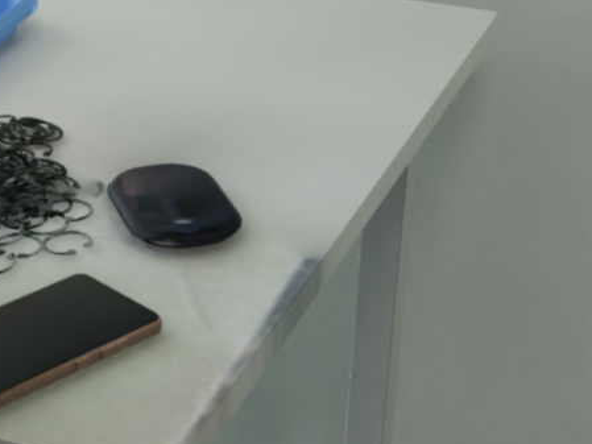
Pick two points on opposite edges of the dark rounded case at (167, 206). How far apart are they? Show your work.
True size ~ 8.5 cm
Edges: (114, 206), (234, 206)
Size in the image = 234 - 114 = 120 px
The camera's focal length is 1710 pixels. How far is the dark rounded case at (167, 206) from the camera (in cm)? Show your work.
Distance from the camera = focal length * true size / size in the image = 1710 * 8.5 / 120 = 121.1 cm
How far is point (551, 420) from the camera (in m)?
1.830
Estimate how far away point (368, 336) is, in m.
1.683
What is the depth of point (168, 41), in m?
1.515
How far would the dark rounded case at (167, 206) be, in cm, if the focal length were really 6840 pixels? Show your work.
Distance from the camera = focal length * true size / size in the image = 6840 * 8.5 / 120 = 484.5 cm
